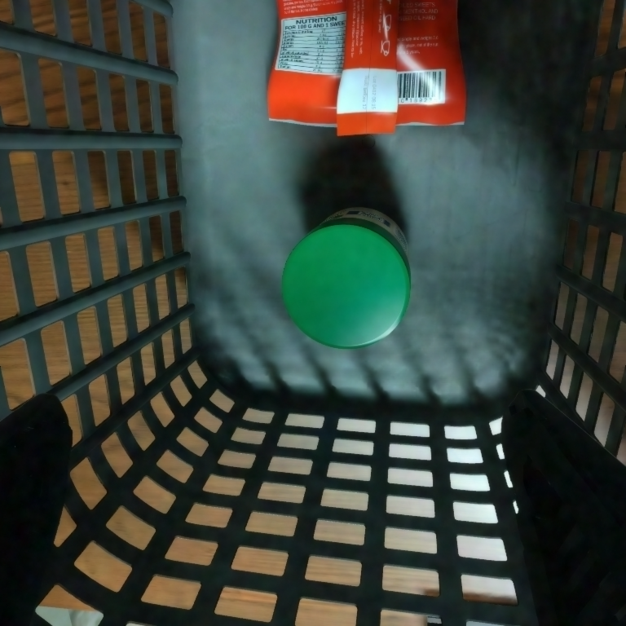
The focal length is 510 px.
Query: Given 500 mm, is the grey plastic basket located at (526, 104) nearer the camera than that? Write 1 for yes and 0 for no.
Result: 1
Query: In terms of depth, which comes first from the camera: the surface at (33, 346) or the surface at (363, 485)?
Result: the surface at (33, 346)
Query: What's the depth of the surface at (368, 69) in this frame, in mm?
Result: 269 mm
Query: Range to the surface at (168, 536), in mm?
Result: 257 mm
Query: Tell me the distance from the viewpoint to the surface at (353, 97). Report lengths in mm.
Result: 274 mm
Query: For this image, is the surface at (16, 148) less than 300 mm away from the camera? Write 1 for yes and 0 for no.
Result: 1
Query: Tell me how far into the scene the surface at (25, 314) sits, measured from the camera. Report lengths in mm.
Result: 211 mm
